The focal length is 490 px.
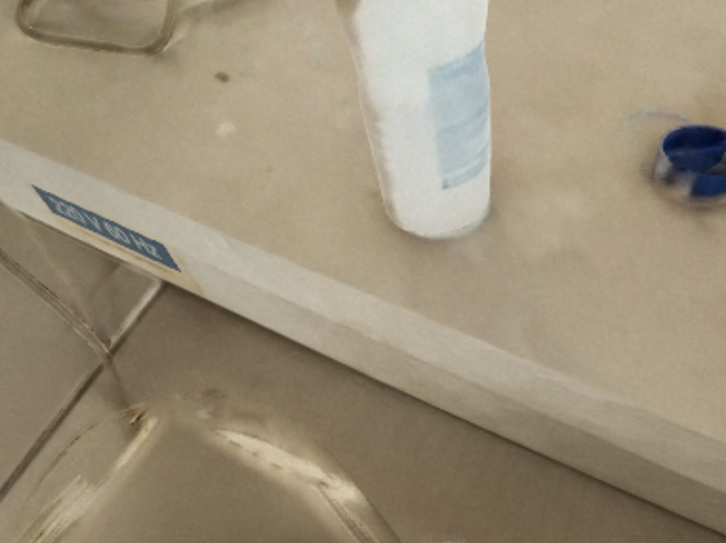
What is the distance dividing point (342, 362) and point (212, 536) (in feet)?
0.375

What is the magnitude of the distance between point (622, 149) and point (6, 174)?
396mm

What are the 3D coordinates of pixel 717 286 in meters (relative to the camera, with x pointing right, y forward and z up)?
(0.137, 0.170, -0.005)

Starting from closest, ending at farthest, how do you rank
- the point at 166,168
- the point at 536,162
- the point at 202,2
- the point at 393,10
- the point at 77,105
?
the point at 393,10 → the point at 536,162 → the point at 166,168 → the point at 77,105 → the point at 202,2

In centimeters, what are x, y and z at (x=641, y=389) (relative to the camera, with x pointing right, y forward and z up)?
(9.6, 15.2, -4.0)

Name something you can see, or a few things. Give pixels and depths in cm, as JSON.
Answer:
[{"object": "white bottle", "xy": [420, 119], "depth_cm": 17.8}, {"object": "blue bottle cap", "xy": [715, 164], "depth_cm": 21.0}]

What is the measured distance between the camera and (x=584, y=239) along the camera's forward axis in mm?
199

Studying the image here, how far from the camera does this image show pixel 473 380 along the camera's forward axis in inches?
8.10

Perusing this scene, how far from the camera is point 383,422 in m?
0.260

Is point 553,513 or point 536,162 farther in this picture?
point 536,162

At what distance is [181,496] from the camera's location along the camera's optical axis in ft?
0.926

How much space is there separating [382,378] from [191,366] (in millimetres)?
128

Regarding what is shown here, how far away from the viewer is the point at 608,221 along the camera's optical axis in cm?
20.3

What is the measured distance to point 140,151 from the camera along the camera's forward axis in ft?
1.014

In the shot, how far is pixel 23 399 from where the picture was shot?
1.196 ft

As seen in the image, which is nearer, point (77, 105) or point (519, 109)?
point (519, 109)

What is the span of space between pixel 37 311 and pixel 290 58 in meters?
0.256

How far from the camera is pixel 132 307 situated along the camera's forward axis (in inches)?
14.65
